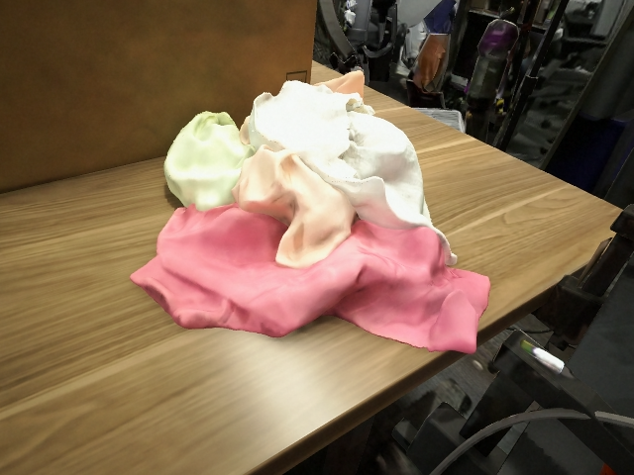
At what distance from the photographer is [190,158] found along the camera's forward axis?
44.5cm

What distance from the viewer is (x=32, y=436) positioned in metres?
0.24

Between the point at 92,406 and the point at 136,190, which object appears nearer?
the point at 92,406

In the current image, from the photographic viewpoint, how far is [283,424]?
25.9 centimetres

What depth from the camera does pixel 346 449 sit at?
0.73 m

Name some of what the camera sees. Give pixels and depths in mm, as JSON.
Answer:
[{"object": "peach cloth", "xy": [302, 189], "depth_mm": 339}, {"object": "white cloth", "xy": [388, 168], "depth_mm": 392}, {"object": "pale green cloth", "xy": [219, 152], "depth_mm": 450}, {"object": "pink cloth", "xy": [408, 303], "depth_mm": 328}]

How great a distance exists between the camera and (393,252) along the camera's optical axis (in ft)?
1.13

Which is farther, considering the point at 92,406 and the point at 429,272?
the point at 429,272

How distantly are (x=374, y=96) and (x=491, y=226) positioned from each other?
0.45 metres

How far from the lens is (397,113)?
746 mm

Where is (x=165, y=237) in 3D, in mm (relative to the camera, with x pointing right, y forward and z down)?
(-143, 383, 0)

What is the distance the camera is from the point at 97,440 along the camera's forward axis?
0.24 meters

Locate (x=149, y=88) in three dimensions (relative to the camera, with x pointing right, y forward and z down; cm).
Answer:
(-19.9, 47.9, -17.7)

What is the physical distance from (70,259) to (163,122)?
0.22 metres

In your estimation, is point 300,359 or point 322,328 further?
point 322,328

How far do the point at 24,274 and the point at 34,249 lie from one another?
1.32 inches

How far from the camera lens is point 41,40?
1.275ft

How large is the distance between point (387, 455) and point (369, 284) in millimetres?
776
